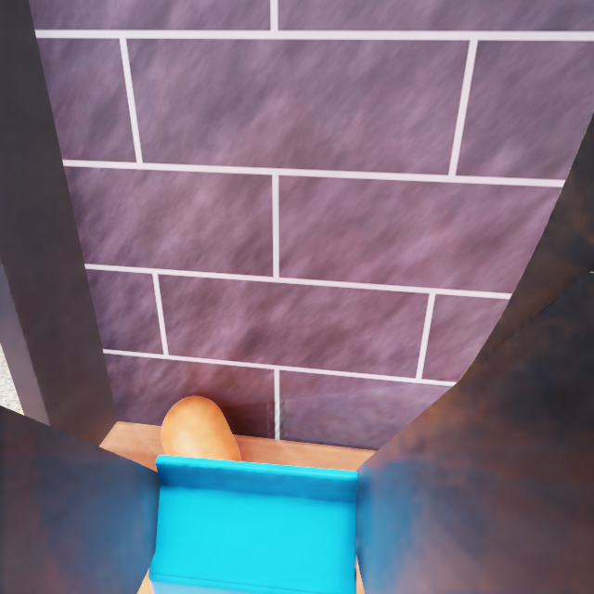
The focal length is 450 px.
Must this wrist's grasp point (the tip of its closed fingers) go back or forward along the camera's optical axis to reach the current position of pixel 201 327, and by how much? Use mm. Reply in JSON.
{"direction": "forward", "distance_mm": 110}

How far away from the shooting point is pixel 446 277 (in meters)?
0.185

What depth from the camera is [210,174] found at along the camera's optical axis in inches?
7.09

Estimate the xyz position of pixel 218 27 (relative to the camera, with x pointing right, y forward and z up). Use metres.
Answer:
(-0.027, 0.157, 0.094)

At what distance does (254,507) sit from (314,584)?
1.9 cm

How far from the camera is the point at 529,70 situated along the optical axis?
149mm

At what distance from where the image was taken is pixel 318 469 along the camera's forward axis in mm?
92

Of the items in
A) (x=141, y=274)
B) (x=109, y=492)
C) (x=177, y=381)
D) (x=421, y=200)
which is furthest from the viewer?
(x=177, y=381)

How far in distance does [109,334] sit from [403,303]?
0.468 feet

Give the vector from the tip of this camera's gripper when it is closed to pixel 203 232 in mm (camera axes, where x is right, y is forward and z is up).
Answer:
(-31, 89, 73)

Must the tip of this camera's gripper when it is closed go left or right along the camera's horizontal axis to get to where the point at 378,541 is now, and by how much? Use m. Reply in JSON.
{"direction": "right", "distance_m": 0.023}

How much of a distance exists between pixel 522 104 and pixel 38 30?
0.579 ft

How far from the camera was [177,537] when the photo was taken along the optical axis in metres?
0.095

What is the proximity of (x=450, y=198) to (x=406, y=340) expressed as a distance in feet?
0.213

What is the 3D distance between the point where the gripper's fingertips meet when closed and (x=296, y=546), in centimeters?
1.5

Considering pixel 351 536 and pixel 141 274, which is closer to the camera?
pixel 351 536

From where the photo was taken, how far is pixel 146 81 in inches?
6.61

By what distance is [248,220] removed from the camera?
186 millimetres

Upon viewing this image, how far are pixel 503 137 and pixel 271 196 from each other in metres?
0.088

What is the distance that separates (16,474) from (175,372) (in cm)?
18.0

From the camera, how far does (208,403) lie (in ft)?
0.728

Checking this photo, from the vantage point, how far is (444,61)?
5.97 inches

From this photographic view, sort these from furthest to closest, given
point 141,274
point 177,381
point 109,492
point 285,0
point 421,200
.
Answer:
point 177,381 → point 141,274 → point 421,200 → point 285,0 → point 109,492

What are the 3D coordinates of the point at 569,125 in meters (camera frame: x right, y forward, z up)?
(0.094, 0.155, 0.059)

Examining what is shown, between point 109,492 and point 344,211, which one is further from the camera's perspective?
point 344,211

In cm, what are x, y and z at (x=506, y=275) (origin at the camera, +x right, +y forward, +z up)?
(8.5, 18.1, 0.9)

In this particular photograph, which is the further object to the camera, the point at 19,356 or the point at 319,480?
the point at 19,356
